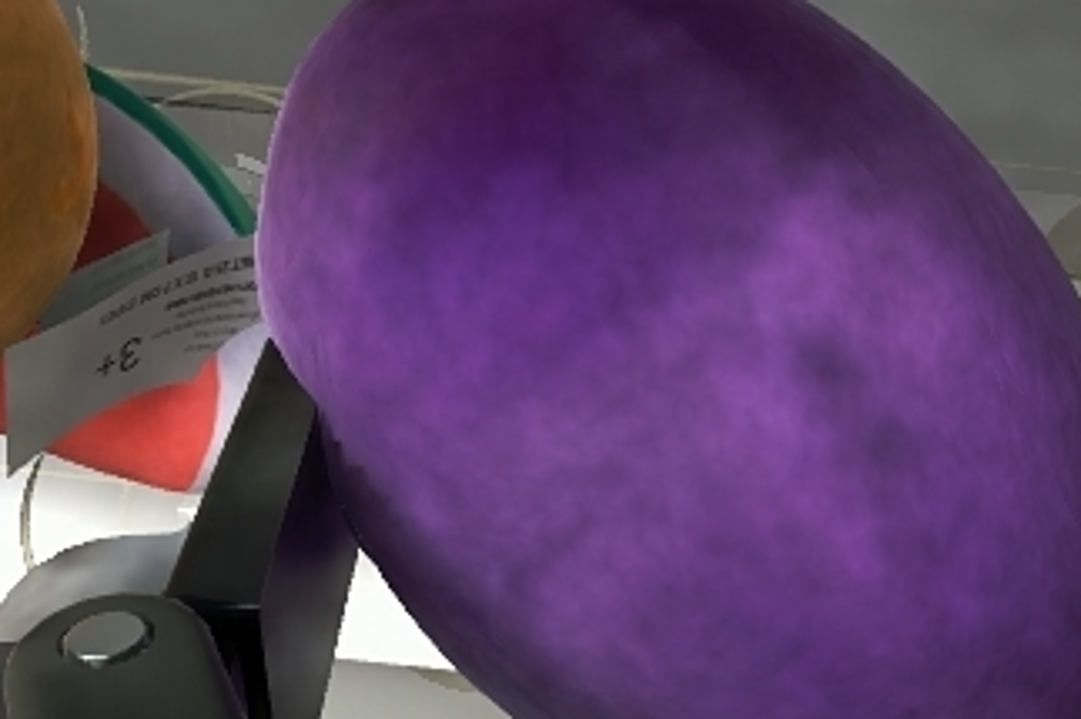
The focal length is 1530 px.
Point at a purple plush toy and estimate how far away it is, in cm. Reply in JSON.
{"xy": [788, 389], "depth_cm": 10.0}
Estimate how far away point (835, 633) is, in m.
0.10
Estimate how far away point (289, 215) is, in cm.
11.8
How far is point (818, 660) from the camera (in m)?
0.10
